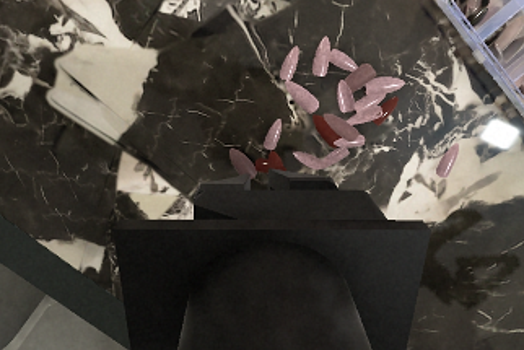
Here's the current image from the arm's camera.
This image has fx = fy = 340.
Distance from the claw tips to the pink nail at (308, 105) is estimated at 0.06 m.
To line the gripper up with the surface at (64, 266), it needs to move 0.15 m to the left.
Along the gripper's own axes, the surface at (378, 91) is offset from the fingertips by 0.08 m to the right, 0.05 m up and 0.02 m forward.
